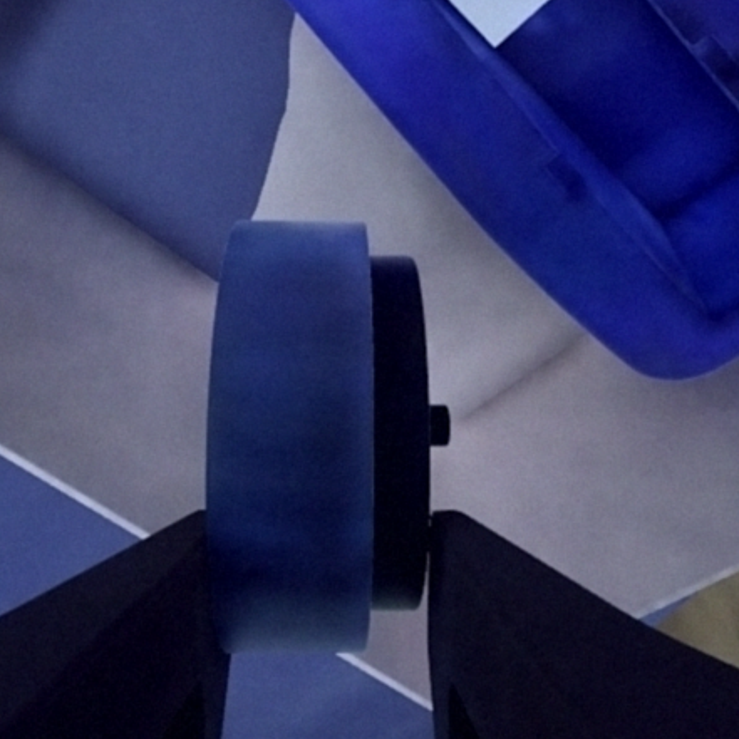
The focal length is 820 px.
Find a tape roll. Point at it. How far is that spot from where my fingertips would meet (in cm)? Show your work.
Where the fingertips would meet: pixel (329, 575), depth ≈ 7.6 cm
Tape roll: pixel (305, 387), depth ≈ 6.3 cm
Ahead = object depth − fingertip depth = 6.3 − 7.6 = -1.3 cm
Right of the fingertips ≈ -0.2 cm
Down from the fingertips ≈ -1.9 cm
Total distance = √(ahead² + right² + down²) = √((-1.3)² + (-0.2)² + (-1.9)²) = 2.3 cm
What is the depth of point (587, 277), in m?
0.12
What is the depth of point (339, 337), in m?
0.07
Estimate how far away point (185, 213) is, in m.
0.17
